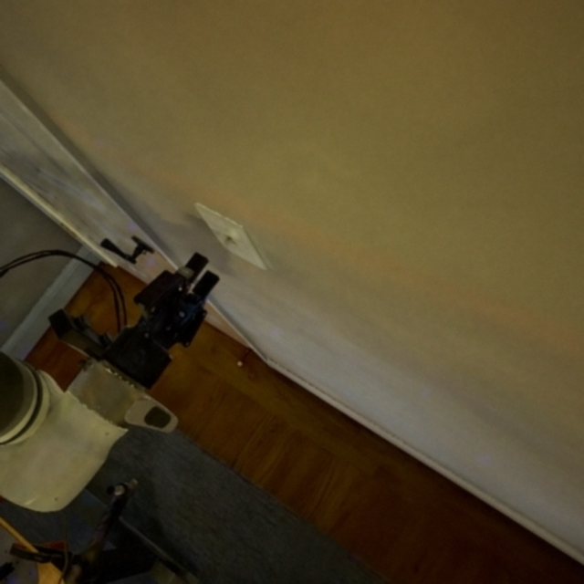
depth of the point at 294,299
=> 84.9cm
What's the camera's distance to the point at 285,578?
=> 176.0cm
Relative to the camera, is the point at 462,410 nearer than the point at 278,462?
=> yep
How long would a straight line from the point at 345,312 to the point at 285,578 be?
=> 138.1cm
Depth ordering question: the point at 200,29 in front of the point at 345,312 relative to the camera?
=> yep
